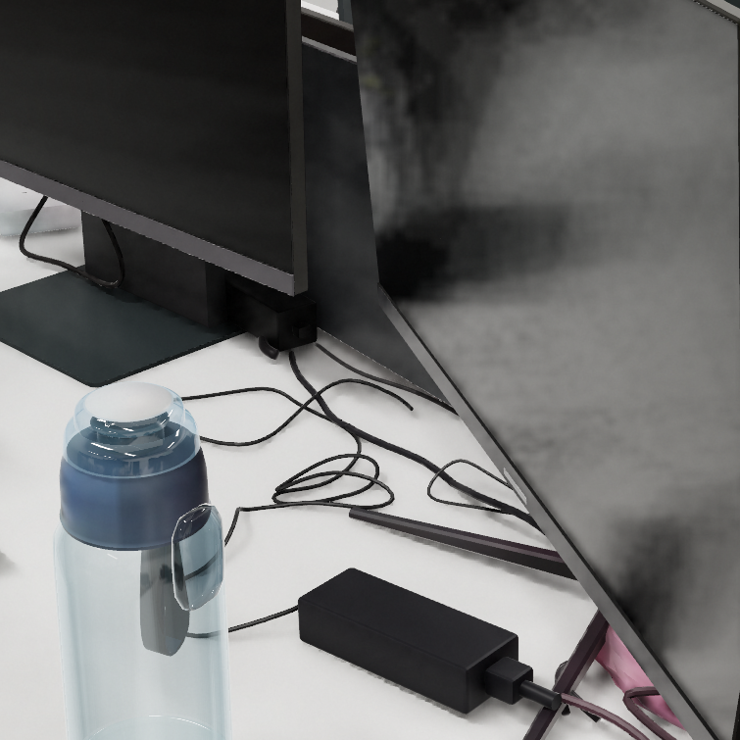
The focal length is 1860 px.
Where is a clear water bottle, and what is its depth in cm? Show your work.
Position in the image: (172, 731)
Edges: (59, 637), (228, 629)
Size in the image = sqrt((228 - 59)**2 + (637 - 629)**2) = 169 px
Actual size ~ 8.4 cm
Distance = focal length * actual size / size in the image = 1860 * 8.4 / 169 = 92.4 cm
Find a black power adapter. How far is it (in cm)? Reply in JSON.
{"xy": [481, 652], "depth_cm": 109.2}
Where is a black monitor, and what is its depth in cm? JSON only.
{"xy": [631, 369], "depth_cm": 88.5}
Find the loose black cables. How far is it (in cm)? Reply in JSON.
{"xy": [286, 484], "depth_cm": 133.6}
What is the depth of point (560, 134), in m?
0.917
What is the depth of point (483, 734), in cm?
108.2
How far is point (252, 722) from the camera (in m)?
1.097
